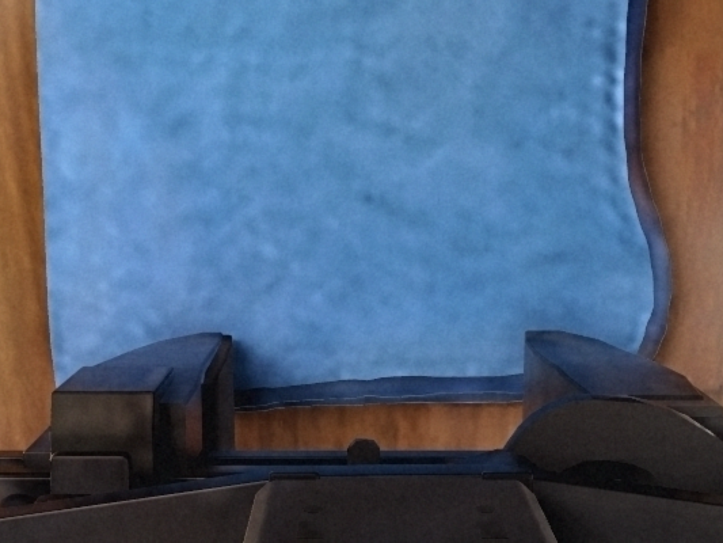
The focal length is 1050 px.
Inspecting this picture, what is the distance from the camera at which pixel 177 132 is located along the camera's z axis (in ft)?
0.55

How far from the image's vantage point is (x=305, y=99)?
0.17 m

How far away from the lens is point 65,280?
0.563 ft

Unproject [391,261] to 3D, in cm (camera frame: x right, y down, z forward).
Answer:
(0.5, -0.2, 17.2)

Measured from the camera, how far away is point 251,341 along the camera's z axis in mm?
173

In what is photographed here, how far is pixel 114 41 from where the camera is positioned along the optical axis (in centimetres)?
16.7

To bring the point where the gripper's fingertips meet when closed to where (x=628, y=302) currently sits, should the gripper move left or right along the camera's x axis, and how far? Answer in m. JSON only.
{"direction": "right", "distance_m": 0.041}

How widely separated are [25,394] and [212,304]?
3.9 centimetres

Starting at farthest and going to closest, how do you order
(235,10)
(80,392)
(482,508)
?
(235,10) → (80,392) → (482,508)

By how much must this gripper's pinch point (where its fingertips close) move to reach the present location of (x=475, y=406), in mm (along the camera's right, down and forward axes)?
(17, 2, 8)

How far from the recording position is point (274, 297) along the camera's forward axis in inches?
6.78

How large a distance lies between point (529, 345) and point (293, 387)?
0.04 m

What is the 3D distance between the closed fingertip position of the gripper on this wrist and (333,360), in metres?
0.01

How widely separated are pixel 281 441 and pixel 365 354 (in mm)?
24

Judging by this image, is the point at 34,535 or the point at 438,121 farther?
the point at 438,121

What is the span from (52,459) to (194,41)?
0.247 feet

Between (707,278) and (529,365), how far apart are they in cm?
4.1

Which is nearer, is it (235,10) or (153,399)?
(153,399)

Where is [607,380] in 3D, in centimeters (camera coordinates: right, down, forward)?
(3.1, 1.4, 13.4)

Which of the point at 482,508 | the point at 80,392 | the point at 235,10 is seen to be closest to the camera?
the point at 482,508

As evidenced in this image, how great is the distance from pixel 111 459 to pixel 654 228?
0.10 m

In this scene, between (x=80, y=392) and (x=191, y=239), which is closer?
(x=80, y=392)

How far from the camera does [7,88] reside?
176 mm

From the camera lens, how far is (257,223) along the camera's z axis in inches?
6.71

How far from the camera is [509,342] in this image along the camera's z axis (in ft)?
0.57

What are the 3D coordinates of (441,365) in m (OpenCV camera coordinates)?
(0.013, 0.016, 0.174)
